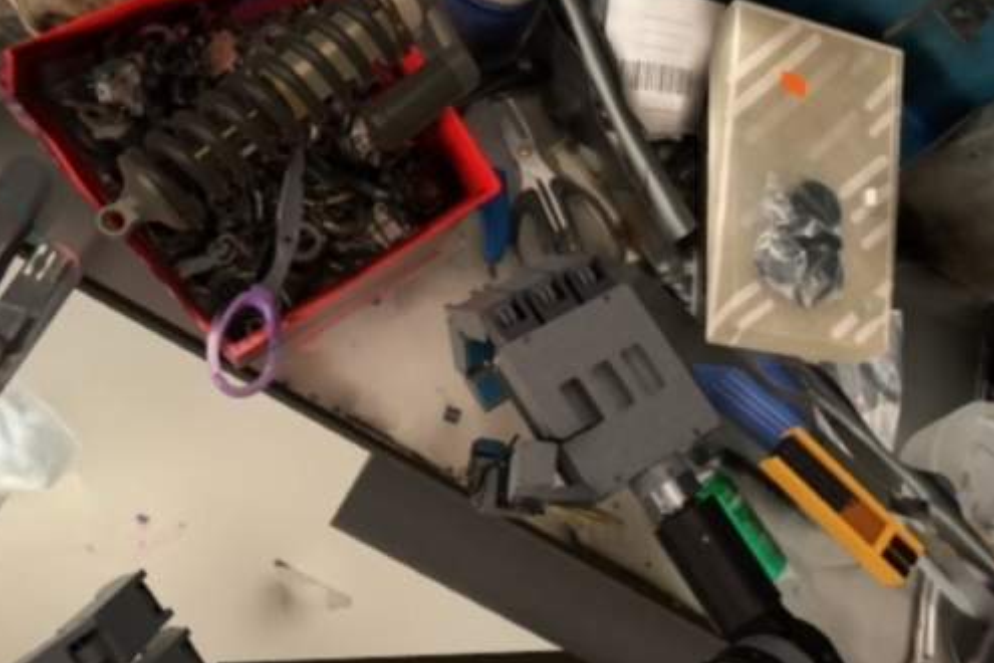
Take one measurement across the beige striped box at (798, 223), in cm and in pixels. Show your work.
Physical size ≈ 26.6 cm
Edge pixels: (792, 355), (808, 20)
Apparent size = √((808 − 792)² + (355 − 20)²) = 335 px
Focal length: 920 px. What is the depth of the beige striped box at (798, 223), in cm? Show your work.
Distance = focal length × physical size / apparent size = 920 × 26.6 / 335 = 73.1 cm
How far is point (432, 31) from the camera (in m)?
0.60
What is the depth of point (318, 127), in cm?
64.4
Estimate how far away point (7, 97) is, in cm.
55.7
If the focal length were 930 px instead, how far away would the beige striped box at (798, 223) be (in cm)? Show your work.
Distance = focal length × physical size / apparent size = 930 × 26.6 / 335 = 73.8 cm
